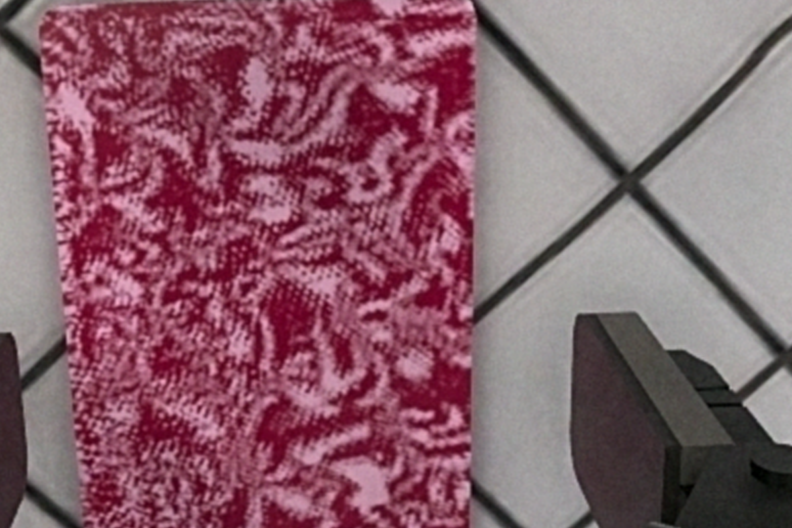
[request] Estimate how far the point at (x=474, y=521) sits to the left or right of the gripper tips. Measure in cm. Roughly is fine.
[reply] 3 to the right
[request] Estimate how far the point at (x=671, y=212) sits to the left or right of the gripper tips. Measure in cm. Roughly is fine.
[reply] 5 to the right
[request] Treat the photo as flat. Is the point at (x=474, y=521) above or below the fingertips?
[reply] below
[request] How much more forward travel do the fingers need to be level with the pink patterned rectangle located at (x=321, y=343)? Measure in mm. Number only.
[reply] 25
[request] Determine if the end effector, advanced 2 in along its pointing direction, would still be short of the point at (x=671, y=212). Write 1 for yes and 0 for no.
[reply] 0
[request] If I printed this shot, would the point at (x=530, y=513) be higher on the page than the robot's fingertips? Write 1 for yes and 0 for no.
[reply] 0
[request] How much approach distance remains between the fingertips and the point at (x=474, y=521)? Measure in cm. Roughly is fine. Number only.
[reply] 3
